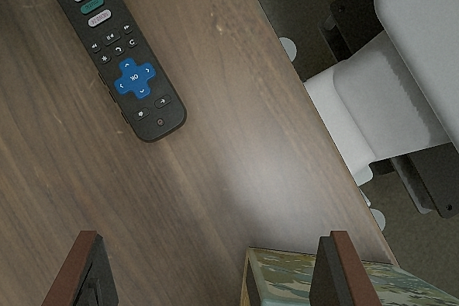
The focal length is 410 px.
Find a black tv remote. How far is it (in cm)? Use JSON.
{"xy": [101, 34], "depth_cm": 28.6}
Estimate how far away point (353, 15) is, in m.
0.782
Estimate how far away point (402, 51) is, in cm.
54.6
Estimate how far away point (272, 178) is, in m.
0.309
